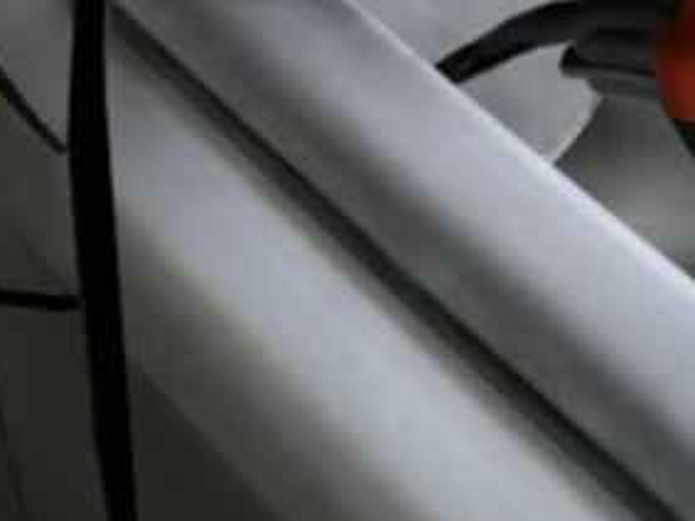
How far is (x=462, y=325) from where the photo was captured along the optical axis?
2.257 feet

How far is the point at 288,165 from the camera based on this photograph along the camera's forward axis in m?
0.74

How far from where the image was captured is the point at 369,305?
70.1 cm

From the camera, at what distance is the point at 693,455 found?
629 millimetres

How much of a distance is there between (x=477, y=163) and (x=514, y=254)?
1.28 inches

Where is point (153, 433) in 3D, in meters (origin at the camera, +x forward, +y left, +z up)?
(0.818, 0.049, -0.044)

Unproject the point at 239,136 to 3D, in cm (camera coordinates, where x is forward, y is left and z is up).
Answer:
(75.8, 2.6, 2.9)

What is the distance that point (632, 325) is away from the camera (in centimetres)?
65.7

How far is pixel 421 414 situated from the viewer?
672mm

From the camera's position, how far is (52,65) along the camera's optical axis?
797 millimetres

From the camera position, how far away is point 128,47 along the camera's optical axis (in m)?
0.80

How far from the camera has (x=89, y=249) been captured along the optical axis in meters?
0.35

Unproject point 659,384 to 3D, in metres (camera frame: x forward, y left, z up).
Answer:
(0.643, -0.063, -0.025)
